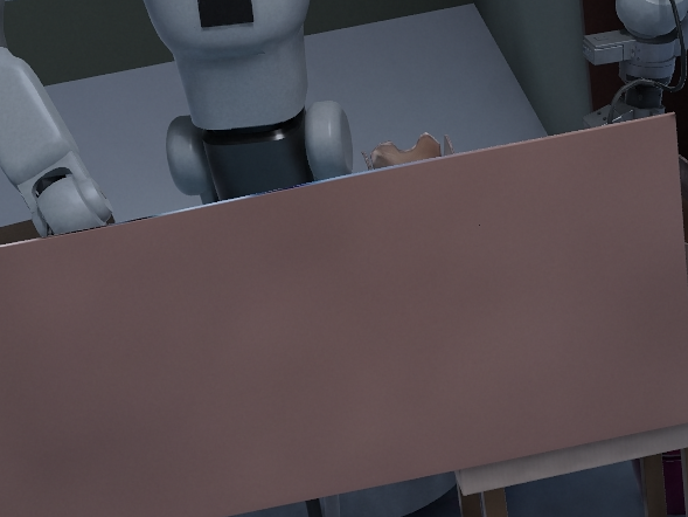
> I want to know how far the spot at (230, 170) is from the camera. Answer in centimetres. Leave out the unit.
345
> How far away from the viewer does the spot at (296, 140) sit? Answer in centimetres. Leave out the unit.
343
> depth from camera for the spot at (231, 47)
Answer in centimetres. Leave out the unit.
329
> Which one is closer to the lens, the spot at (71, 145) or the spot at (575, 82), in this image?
spot at (71, 145)
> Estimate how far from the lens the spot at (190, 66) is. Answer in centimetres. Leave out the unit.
334
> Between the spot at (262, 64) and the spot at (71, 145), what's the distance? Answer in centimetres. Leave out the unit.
46
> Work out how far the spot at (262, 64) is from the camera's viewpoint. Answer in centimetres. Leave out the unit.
333
